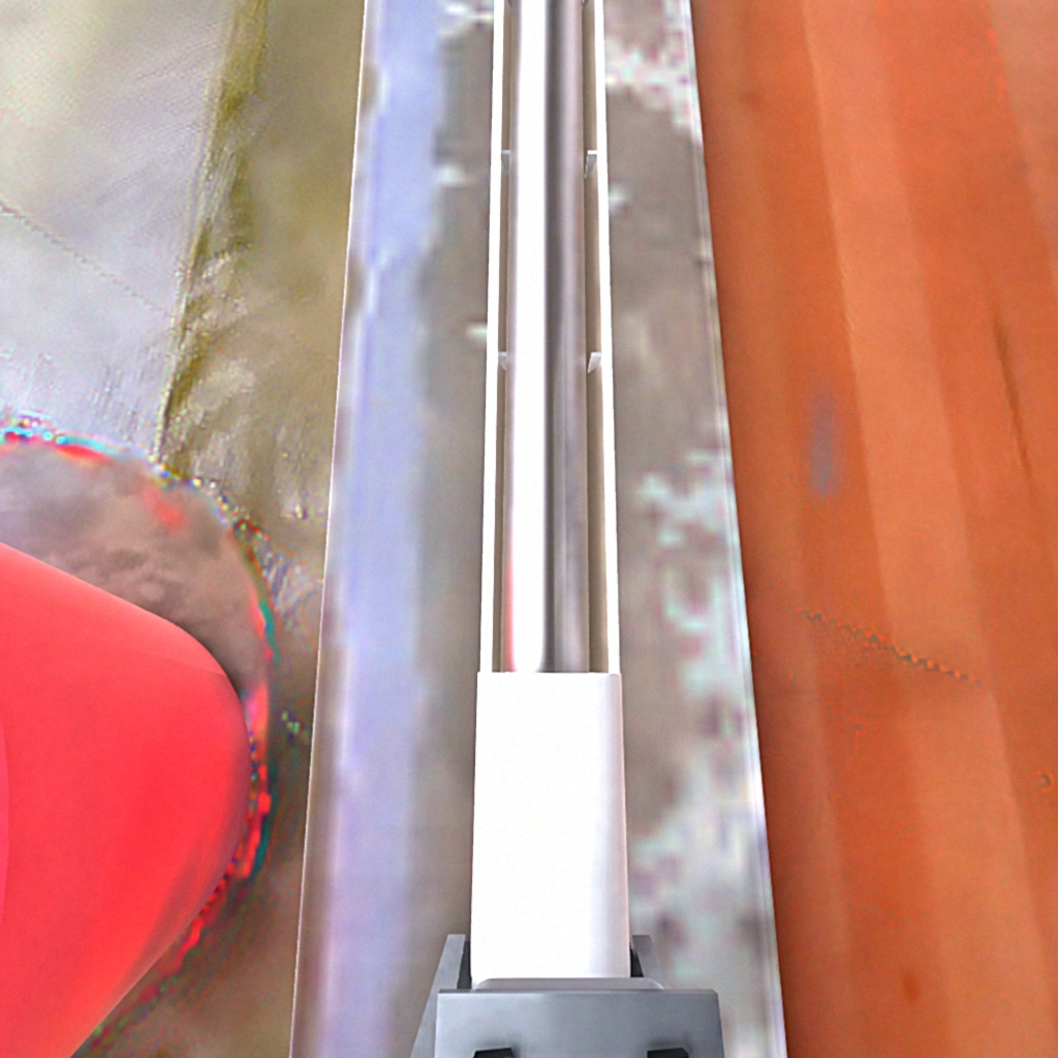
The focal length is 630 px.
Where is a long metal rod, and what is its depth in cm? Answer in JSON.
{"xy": [536, 644], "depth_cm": 14.6}
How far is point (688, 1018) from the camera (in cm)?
6.0
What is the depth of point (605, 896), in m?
0.13
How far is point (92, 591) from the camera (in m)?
0.29
